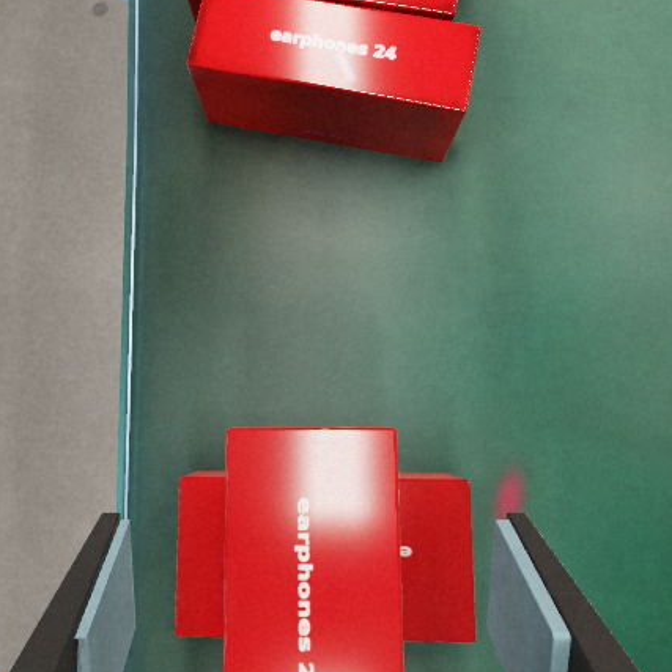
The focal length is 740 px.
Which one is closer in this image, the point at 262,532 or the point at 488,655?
the point at 262,532

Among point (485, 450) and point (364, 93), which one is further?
point (485, 450)

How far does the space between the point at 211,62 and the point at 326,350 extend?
0.14 metres

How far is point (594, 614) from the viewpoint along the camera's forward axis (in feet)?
0.46

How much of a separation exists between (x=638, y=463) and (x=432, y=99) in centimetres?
19.4

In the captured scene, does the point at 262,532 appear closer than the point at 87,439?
Yes

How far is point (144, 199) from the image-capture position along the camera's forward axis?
37.0 cm

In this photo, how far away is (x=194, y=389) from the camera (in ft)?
1.18

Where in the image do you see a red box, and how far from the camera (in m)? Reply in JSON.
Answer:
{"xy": [313, 82], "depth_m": 0.312}

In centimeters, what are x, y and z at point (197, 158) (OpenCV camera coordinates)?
(-7.1, -9.2, 37.3)

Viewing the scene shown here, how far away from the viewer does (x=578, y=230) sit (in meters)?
0.37

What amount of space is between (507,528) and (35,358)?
45.5cm

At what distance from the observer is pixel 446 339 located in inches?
14.40

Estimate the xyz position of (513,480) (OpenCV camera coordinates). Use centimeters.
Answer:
(8.2, 6.7, 35.9)

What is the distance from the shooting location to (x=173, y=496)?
35.4cm

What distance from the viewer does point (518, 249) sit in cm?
37.2

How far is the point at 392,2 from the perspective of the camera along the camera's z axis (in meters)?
0.32

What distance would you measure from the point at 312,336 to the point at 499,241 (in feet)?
0.34
